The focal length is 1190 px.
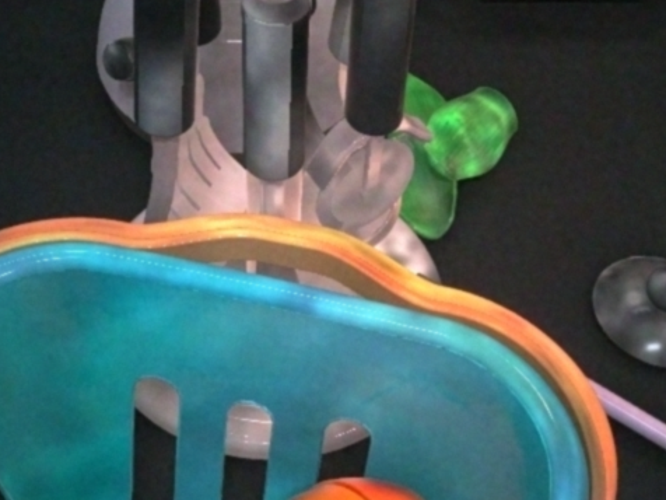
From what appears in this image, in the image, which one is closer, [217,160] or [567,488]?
[567,488]

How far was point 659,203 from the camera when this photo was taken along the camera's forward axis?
0.531 m

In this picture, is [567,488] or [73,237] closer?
[567,488]

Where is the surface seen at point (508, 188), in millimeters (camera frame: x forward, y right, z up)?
(530, 78, 27)

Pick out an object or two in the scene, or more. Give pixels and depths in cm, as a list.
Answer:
- small toy lid [638, 290]: 48.2 cm
- green toy vegetable [486, 112]: 53.1 cm
- toy kitchen utensil [269, 111]: 33.1 cm

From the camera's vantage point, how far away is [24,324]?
331 millimetres

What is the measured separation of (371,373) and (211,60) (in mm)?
202

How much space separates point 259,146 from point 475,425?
9.9cm

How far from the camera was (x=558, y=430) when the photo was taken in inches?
11.80

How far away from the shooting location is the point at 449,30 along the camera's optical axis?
0.594m

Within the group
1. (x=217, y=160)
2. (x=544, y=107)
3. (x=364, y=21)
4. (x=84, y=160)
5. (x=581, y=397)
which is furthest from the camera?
(x=544, y=107)

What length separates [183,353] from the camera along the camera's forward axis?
0.341 m

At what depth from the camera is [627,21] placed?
0.610 meters

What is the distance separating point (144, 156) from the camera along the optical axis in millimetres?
524

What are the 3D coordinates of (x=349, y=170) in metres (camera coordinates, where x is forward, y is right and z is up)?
(0.381, 0.005, 0.026)

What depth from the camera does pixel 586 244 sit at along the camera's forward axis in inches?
20.19

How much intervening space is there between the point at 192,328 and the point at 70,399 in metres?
0.050

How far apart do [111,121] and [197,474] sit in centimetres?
21.2
